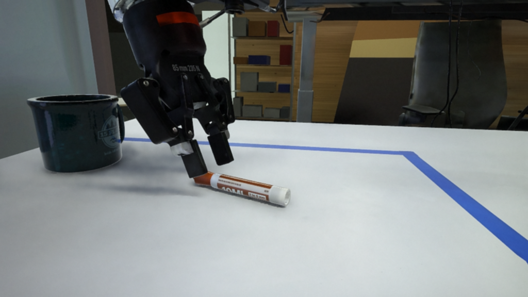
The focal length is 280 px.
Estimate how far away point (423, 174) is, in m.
0.382
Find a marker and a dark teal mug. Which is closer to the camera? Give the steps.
Marker: pixel (277, 195), depth: about 28.2 cm
Dark teal mug: pixel (80, 144), depth: about 35.7 cm
Depths: 28.2 < 35.7
Closer: marker
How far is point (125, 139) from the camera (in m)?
0.537
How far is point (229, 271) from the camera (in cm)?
19.4
